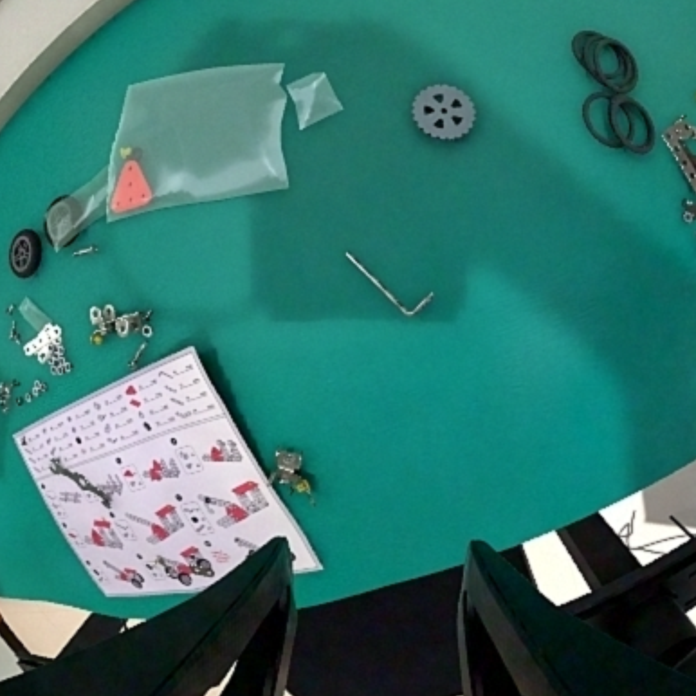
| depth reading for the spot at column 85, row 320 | 23.5 cm |
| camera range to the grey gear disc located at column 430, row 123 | 19.0 cm |
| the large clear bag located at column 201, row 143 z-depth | 20.4 cm |
